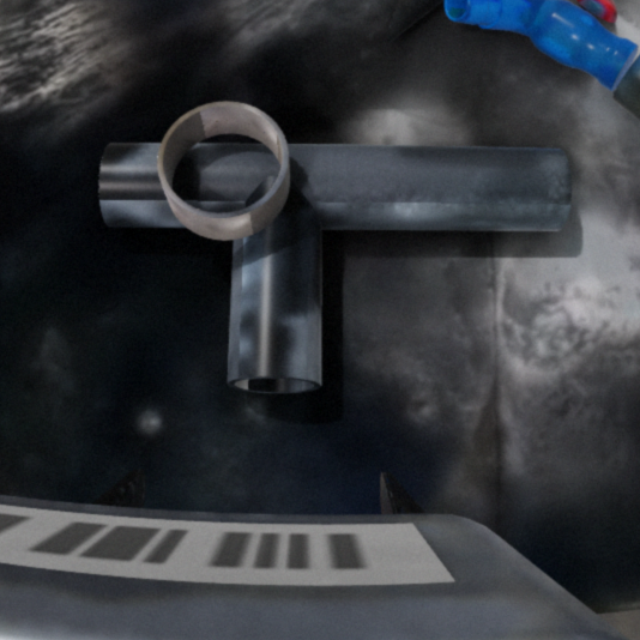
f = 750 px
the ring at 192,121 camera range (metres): 0.246
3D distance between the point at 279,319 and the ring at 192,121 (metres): 0.074
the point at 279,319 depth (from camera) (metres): 0.244
